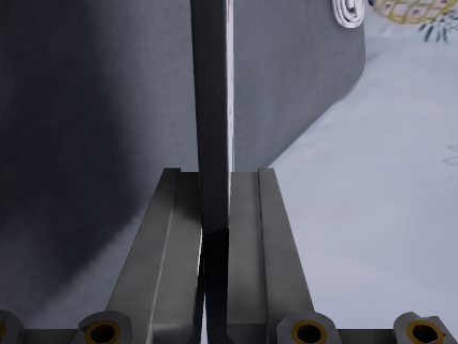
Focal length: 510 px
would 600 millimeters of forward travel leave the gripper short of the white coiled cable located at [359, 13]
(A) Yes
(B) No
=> B
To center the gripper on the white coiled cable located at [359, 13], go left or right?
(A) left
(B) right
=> B
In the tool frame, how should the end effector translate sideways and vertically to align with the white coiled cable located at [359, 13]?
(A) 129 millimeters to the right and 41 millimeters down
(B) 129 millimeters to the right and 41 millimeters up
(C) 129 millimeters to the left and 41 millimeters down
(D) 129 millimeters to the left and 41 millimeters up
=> A
